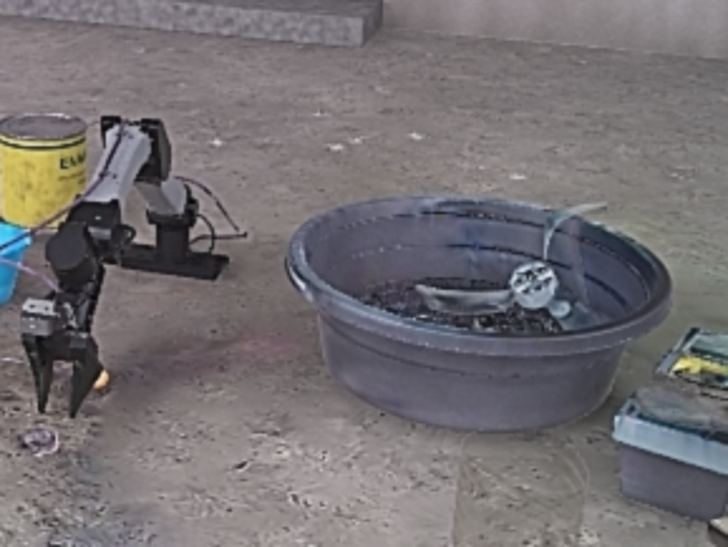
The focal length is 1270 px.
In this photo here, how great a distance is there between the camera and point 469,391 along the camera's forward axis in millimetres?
1765

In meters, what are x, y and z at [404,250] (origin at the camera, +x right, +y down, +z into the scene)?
(0.068, -0.039, 2.172)

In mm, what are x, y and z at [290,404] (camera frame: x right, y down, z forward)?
(-107, 191, 1851)

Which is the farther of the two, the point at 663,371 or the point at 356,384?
the point at 356,384

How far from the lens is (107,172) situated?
5.883ft

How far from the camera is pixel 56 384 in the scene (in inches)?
72.91

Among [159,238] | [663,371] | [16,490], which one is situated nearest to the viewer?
[16,490]

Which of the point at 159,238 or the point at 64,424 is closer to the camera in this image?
the point at 64,424

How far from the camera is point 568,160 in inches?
121.39

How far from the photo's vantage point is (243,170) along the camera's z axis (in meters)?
2.853

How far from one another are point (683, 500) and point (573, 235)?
59.8 centimetres

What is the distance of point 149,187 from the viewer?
2.024m

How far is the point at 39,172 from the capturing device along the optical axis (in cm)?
229.2

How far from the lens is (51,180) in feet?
7.561

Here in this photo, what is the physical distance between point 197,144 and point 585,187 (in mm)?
907

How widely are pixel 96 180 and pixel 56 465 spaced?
0.408 metres

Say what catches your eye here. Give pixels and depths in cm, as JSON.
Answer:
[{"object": "translucent fan blade", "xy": [532, 281], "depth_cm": 205.5}]

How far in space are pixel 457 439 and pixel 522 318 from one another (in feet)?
1.212
